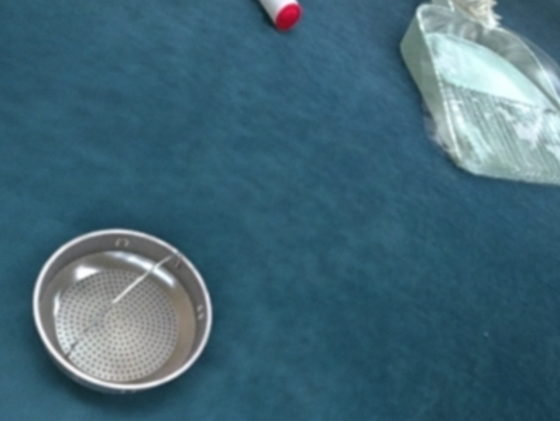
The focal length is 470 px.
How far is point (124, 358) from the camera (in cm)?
14.2
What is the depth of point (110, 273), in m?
0.15
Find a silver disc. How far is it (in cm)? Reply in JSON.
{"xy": [143, 341], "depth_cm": 14.7}
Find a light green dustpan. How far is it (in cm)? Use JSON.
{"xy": [457, 58], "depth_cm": 29.9}
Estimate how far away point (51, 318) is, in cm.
13.8
